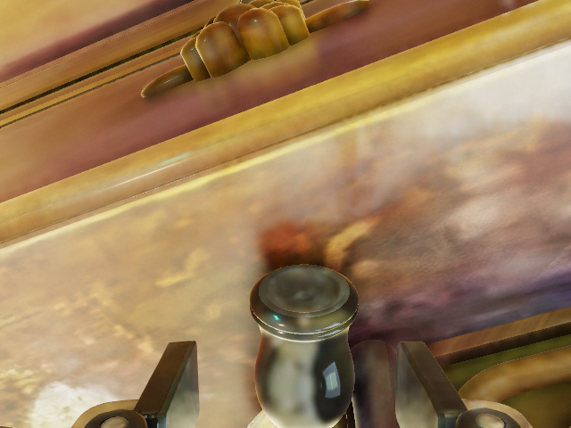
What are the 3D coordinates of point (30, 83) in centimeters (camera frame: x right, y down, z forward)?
(-36.5, -18.7, 76.9)

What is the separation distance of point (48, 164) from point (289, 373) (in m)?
0.16

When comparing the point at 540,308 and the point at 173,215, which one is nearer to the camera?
the point at 173,215

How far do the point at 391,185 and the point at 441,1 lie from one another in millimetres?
107

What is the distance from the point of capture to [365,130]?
16.8cm

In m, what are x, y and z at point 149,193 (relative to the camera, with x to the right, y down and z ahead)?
(-0.045, -0.007, 0.179)

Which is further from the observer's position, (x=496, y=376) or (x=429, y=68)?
(x=496, y=376)

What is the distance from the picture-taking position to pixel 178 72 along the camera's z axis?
0.29 meters

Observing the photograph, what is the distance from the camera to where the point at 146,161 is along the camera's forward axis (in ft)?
0.59

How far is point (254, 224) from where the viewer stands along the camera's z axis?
186mm

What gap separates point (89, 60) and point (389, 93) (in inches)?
26.35

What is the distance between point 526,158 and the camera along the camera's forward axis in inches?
6.80

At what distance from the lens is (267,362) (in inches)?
7.12

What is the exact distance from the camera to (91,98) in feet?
1.15

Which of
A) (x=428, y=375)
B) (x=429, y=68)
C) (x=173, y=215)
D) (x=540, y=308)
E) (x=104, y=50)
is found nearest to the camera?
(x=428, y=375)

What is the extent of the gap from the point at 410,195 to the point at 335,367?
6.3 centimetres

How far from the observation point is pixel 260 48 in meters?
0.27

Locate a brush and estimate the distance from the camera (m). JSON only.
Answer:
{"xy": [306, 384], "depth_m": 0.176}
